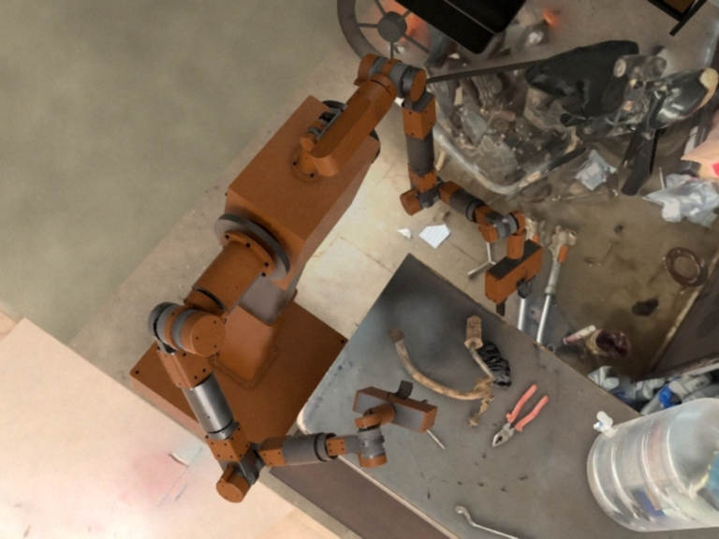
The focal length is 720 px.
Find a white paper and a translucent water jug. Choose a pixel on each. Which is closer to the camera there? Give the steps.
White paper: at (440, 233), depth ~ 325.6 cm
Translucent water jug: at (657, 447), depth ~ 157.9 cm
Compare the depths: 157.9 < 325.6
Closer: translucent water jug
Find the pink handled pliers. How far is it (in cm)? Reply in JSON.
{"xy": [506, 429], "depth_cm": 185.7}
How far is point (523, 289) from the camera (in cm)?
177.9
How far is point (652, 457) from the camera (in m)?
1.60
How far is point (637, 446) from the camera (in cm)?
165.8
